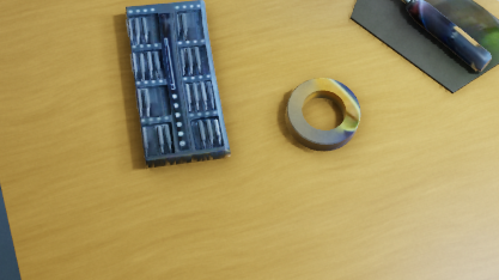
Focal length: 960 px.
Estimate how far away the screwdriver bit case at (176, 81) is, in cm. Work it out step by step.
Physical span: about 6.7 cm
Endpoints: (135, 88), (215, 76)
Apparent span = sqrt((215 - 135)^2 + (88 - 76)^2) = 81 px
Distance from the camera = focal length * physical span / apparent span = 960 * 6.7 / 81 = 79.4 cm
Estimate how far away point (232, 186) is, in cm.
79.3
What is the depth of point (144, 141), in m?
0.78
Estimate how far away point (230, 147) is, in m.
0.81
